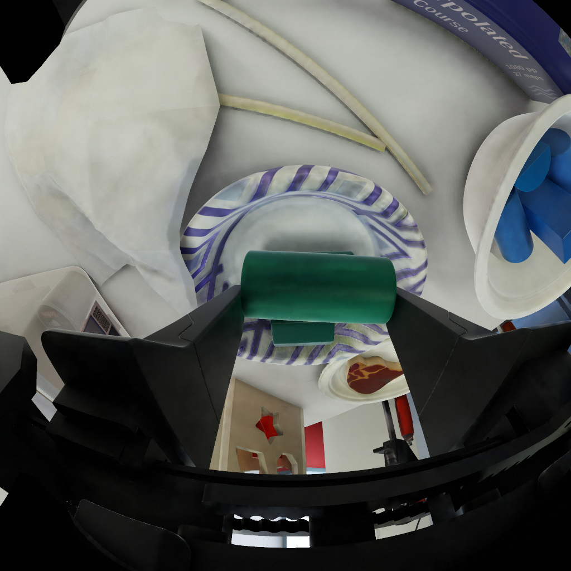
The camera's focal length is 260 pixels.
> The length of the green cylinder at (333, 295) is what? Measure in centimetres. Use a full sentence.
The actual length of the green cylinder at (333, 295) is close to 6.0 cm.
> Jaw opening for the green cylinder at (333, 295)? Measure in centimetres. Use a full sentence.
For the green cylinder at (333, 295), the width is 2.7 cm.
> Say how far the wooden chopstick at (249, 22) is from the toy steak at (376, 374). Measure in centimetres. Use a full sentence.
distance from the wooden chopstick at (249, 22) to the toy steak at (376, 374) is roughly 30.8 cm
